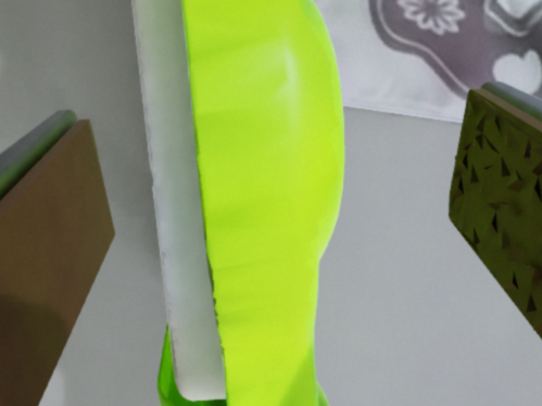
**Question:** Let me know whether the spot at (489, 12) is farther from the camera than 100 mm.
[A] Yes
[B] No
**Answer:** [A] Yes

**Question:** Let me know whether the spot at (468, 314) is farther from the camera than 100 mm.
[A] No
[B] Yes
**Answer:** [B] Yes

**Question:** Let me know whether the spot at (149, 394) is farther from the camera than 220 mm.
[A] No
[B] Yes
**Answer:** [B] Yes

**Question:** Let me know whether the spot at (149, 254) is farther from the camera than 370 mm.
[A] Yes
[B] No
**Answer:** [B] No

**Question:** Let me know whether the spot at (281, 394) is farther from the camera than 70 mm.
[A] Yes
[B] No
**Answer:** [A] Yes

**Question:** Let me know whether the spot at (218, 270) is farther from the camera than 120 mm.
[A] Yes
[B] No
**Answer:** [B] No

**Question:** Range to the spot at (249, 230)?
[A] 68 mm
[B] 16 mm
[C] 140 mm
[D] 33 mm
**Answer:** [A] 68 mm

